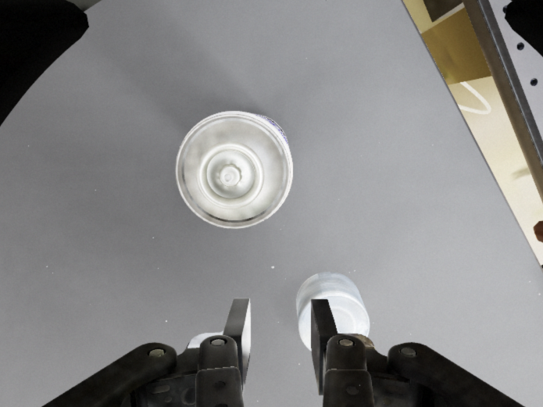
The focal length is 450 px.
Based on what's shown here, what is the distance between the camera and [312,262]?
1.333 feet

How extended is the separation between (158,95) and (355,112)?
168 mm

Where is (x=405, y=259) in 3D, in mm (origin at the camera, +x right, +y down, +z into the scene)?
(121, 51, 404)

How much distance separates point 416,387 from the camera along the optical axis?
0.131 metres

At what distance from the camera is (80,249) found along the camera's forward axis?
16.10 inches

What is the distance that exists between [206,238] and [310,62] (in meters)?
0.177

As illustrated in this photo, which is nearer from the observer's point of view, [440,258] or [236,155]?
[236,155]

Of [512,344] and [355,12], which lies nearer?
[355,12]

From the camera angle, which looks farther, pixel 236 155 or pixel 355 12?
pixel 355 12

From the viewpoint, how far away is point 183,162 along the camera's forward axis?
0.749 feet

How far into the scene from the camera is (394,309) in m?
0.413

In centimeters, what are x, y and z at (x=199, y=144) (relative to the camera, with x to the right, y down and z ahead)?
(-3.5, -2.9, 21.7)

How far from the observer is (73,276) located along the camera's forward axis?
0.414 m

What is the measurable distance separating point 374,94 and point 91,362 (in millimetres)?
360

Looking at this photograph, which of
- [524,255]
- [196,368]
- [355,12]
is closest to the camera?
[196,368]

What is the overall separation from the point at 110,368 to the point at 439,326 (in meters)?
0.358

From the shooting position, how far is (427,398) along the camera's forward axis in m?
0.138

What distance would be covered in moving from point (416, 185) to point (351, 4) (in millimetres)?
160

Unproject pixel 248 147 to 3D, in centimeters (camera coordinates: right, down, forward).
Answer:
(-1.1, -2.6, 20.9)

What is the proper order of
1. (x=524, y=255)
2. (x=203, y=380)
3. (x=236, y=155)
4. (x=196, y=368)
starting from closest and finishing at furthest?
(x=203, y=380)
(x=196, y=368)
(x=236, y=155)
(x=524, y=255)

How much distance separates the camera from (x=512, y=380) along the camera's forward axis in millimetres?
423

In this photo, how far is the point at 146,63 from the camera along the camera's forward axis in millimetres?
378

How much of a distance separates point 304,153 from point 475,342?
0.239m
